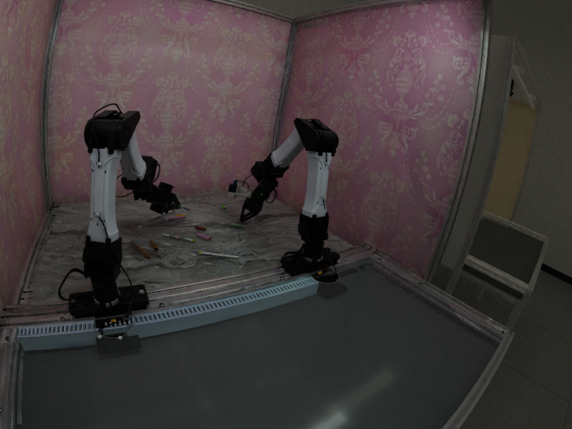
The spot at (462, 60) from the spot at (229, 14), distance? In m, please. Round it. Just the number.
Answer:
1.08
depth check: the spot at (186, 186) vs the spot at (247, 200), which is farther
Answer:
spot at (186, 186)
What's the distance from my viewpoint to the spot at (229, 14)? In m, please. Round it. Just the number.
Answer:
1.13
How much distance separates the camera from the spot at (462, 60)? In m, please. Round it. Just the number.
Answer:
0.68
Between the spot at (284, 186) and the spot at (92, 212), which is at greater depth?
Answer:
spot at (284, 186)
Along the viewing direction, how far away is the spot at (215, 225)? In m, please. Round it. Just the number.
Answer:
1.09
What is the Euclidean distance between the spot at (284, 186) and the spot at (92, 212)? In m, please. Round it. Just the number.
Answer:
1.13
